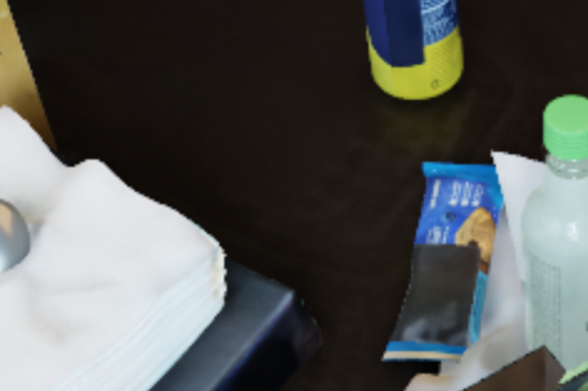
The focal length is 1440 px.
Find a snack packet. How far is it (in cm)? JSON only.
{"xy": [444, 295], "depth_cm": 76.3}
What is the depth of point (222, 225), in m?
0.834
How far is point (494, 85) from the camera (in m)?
0.903
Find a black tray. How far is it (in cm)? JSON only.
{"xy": [252, 329], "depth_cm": 72.4}
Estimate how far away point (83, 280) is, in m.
0.702
